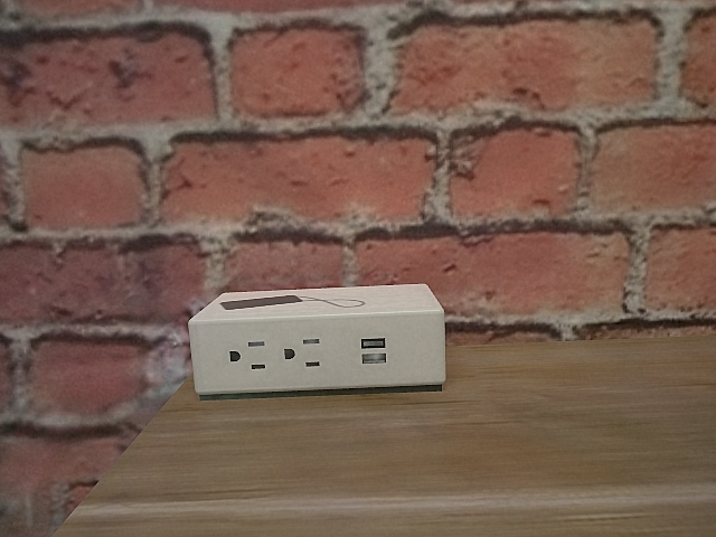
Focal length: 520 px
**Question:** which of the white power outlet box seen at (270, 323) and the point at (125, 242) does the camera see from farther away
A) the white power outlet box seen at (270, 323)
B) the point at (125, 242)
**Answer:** B) the point at (125, 242)

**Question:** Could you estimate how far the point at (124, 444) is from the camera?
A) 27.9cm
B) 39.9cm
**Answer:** B) 39.9cm

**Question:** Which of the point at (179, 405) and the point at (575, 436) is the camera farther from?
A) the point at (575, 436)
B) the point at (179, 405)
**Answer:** B) the point at (179, 405)

